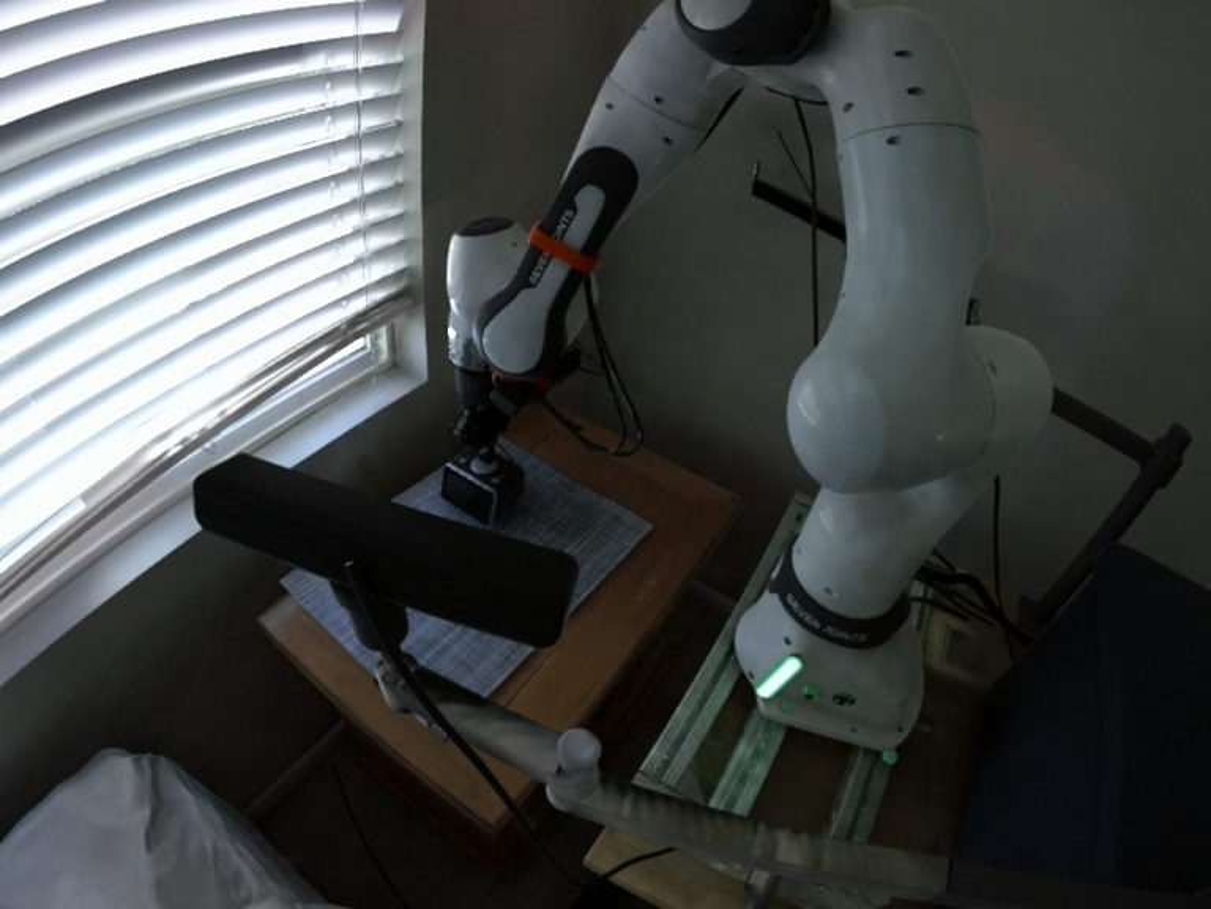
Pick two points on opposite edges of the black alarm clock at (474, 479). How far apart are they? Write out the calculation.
Physical size ≈ 11.4 cm
Endpoints: (447, 463), (513, 502)
Size in the image = √((513 − 447)² + (502 − 463)²) = 77 px
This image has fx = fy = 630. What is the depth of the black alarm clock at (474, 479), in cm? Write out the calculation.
Depth = focal length × physical size / size in the image = 630 × 11.4 / 77 = 93.3 cm
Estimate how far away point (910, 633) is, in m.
0.56
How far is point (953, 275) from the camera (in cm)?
34.4
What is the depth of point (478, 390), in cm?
77.1
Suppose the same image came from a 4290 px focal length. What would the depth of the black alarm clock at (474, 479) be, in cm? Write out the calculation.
Depth = focal length × physical size / size in the image = 4290 × 11.4 / 77 = 635.1 cm
